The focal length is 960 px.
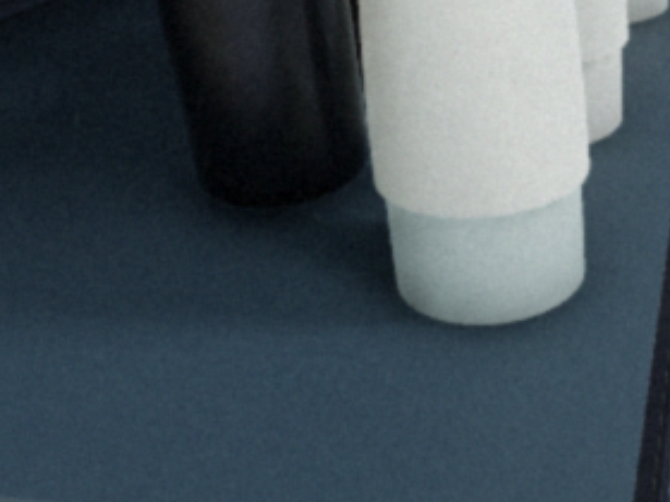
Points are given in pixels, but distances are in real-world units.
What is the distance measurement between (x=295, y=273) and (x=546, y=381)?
0.066m

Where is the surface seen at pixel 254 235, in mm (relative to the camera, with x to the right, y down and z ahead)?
(-17, -4, 226)

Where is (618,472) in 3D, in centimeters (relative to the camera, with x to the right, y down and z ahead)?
(4.2, 3.3, 14.1)

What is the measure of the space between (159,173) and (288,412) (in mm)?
117

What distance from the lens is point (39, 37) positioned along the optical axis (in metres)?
0.412

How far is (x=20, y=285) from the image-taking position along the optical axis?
0.728 ft

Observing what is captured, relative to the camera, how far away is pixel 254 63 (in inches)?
8.42

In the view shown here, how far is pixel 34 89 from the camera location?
1.141 feet

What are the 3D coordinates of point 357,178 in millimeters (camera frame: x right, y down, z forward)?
(6, -19, 245)

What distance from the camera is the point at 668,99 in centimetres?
26.2

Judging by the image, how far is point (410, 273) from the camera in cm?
18.3

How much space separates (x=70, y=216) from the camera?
25.0cm

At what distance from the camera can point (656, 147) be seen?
236mm

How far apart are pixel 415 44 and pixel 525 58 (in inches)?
0.72

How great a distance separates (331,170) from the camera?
23.1 cm
